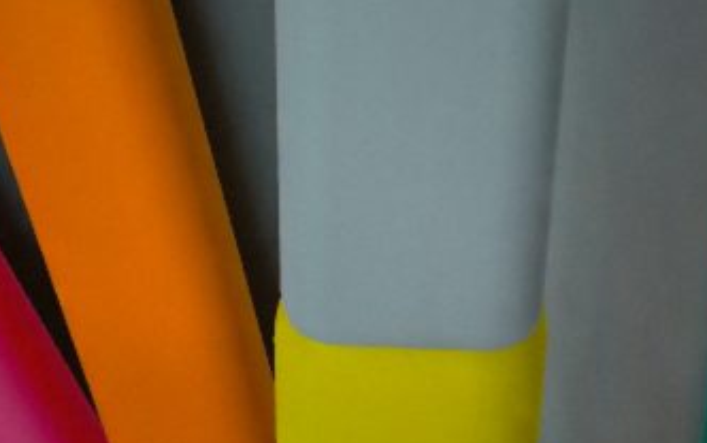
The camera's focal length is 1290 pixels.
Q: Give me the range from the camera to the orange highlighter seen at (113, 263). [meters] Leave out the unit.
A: 0.100
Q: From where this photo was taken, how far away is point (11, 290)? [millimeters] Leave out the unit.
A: 111
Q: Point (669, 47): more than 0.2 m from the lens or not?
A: No.
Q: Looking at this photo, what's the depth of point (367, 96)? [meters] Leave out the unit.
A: 0.056
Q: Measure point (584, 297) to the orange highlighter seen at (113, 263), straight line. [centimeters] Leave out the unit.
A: 3.6
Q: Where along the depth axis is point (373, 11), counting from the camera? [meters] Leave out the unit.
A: 0.054
